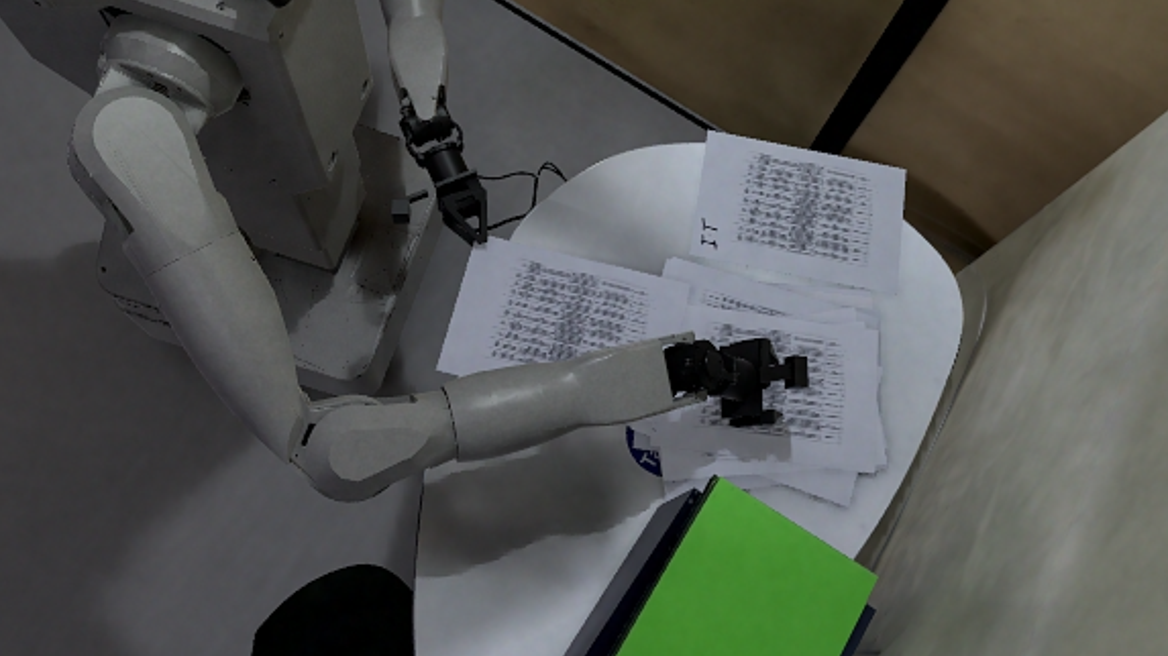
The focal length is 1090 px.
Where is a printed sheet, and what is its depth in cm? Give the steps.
Location: (789, 202)
Edges: (699, 192), (900, 231)
Size in pixels = sqrt((900 - 699)**2 + (231 - 192)**2) = 205 px
Actual size ~ 32.6 cm
Depth = focal length * actual size / size in pixels = 1090 * 32.6 / 205 = 173.3 cm
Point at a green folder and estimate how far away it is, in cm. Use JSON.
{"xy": [730, 563], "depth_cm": 124.0}
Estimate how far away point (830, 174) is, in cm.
174.4
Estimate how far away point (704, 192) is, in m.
1.703
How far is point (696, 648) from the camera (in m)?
1.202
